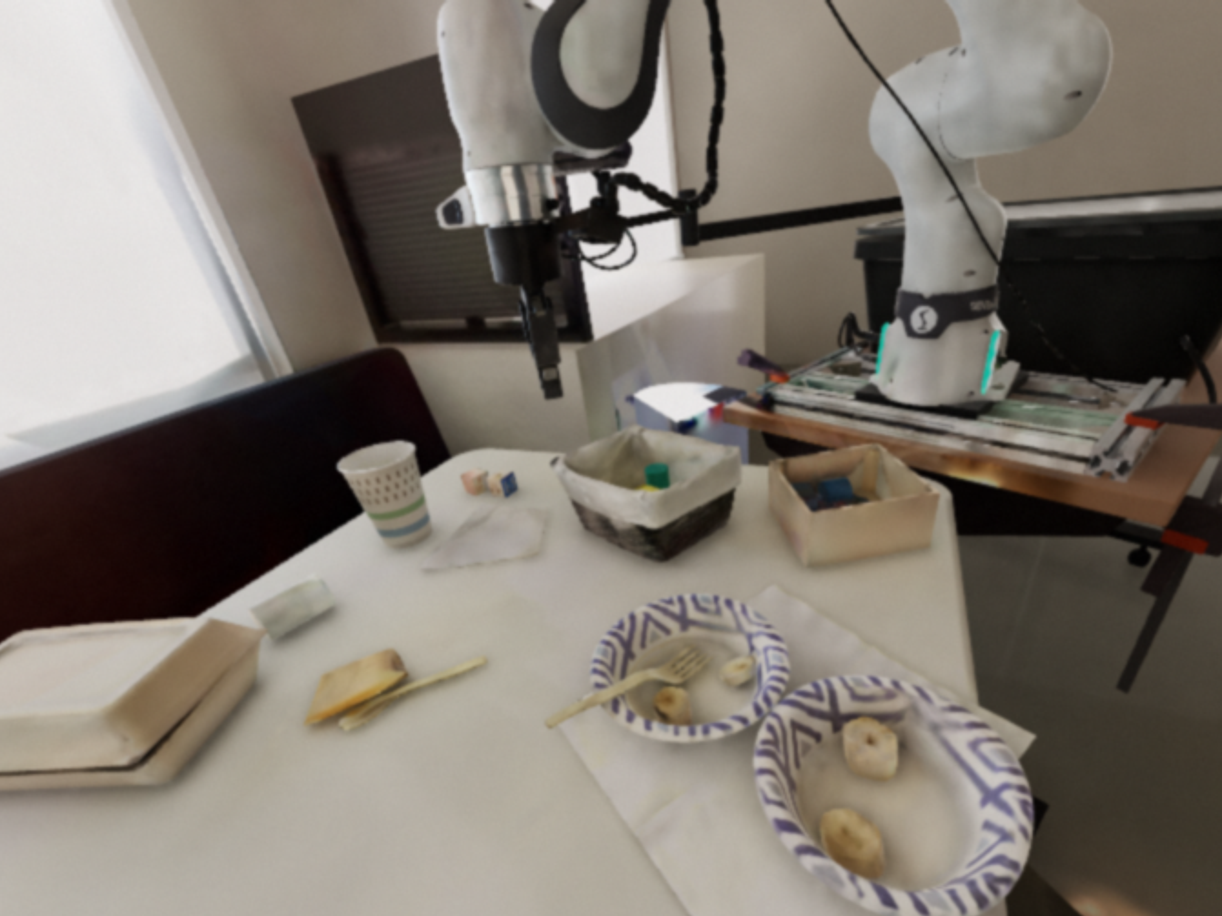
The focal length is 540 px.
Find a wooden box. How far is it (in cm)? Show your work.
Pixel: (876, 521)
Opposite edges: (774, 516), (935, 489)
Size in pixels = √((935 - 774)² + (516 - 489)²) = 163 px
True size ≈ 16.8 cm
Distance from the camera = focal length × true size / size in pixels = 540 × 16.8 / 163 = 55.7 cm
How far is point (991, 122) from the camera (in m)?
0.558
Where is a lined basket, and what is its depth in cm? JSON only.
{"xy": [631, 521], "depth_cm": 56.1}
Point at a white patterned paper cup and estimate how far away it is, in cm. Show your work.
Pixel: (376, 488)
Opposite edges: (373, 444), (396, 549)
Size in pixels = √((396 - 373)² + (549 - 444)²) = 107 px
True size ≈ 13.5 cm
Distance from the camera = focal length × true size / size in pixels = 540 × 13.5 / 107 = 68.1 cm
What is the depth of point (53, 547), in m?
0.858
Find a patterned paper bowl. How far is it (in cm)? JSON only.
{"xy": [955, 813], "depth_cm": 32.2}
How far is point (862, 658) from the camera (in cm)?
43.3
